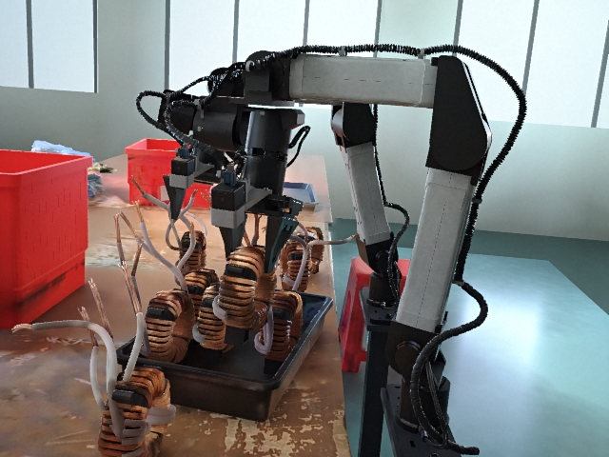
Prompt: Give me the range from the camera to the toroid seen at (142, 406).
Response: 629 mm.

Prompt: the depth at pixel (30, 424)?
Response: 758 mm.

Prompt: delta depth pixel (155, 93) vs pixel (119, 379)?
Response: 373 mm.

Prompt: How distant is the toroid seen at (142, 406) from pixel (30, 424)?
Response: 225 mm.

Prompt: What's the z-distance of pixel (39, 370) from the camera?
Response: 896 mm.

Prompt: Depth-wise, which is further back, pixel (86, 226) or pixel (256, 339)?
Response: Pixel (86, 226).

